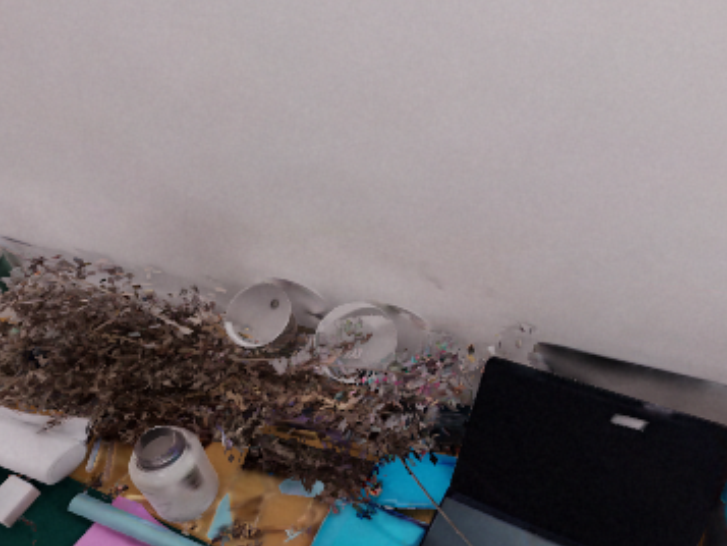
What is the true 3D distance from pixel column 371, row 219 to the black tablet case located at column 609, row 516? 44.4 centimeters.
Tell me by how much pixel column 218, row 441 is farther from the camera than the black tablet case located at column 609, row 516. 24.0 centimeters.
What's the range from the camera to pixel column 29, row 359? 92.8 centimeters.
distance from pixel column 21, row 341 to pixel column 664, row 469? 91.8 centimeters.
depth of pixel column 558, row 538 61.5 centimeters.
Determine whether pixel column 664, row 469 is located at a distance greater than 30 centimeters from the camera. Yes.
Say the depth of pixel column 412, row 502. 68.8 centimeters.
